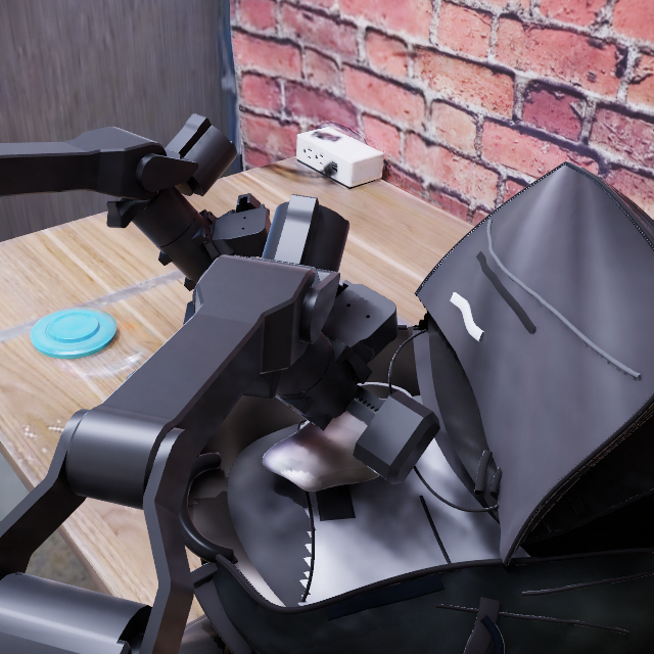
The white power strip at (329, 155) closer than 2.5 m to the lens? Answer yes or no.
Yes
Quick one: depth of the spot at pixel (249, 29)? Reply in plain English.
It's 1.47 m away.
How far into the scene is the spot at pixel (234, 652), counting from the camera? Reply in plain English.
The spot at pixel (234, 652) sits about 0.60 m away.
